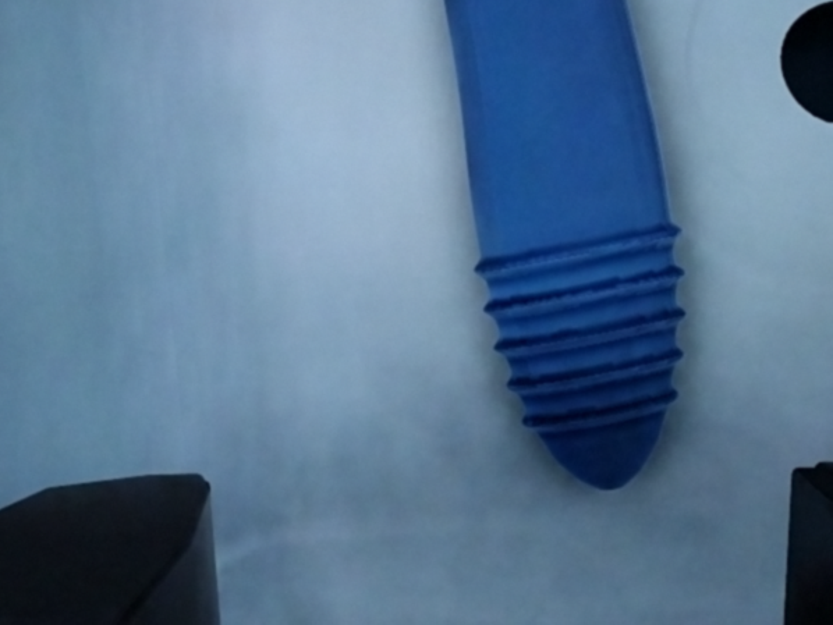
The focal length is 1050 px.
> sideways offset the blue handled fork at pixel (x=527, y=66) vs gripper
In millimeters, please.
8 right
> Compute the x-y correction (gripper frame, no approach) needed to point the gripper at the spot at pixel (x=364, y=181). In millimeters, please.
11 left, 17 up
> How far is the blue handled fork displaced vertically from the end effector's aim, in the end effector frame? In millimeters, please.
33 up
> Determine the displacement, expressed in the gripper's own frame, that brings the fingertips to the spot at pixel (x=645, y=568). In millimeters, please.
26 right, 33 down, 55 forward
